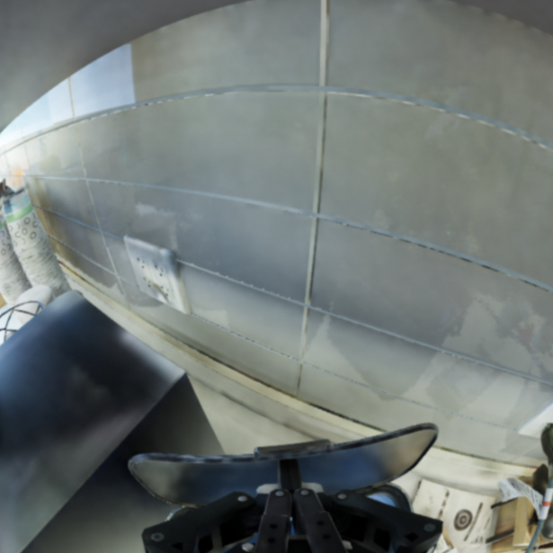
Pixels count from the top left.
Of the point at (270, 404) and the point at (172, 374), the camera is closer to the point at (172, 374).
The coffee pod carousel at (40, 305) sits 316mm from the camera.
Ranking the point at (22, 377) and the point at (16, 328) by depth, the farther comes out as the point at (16, 328).
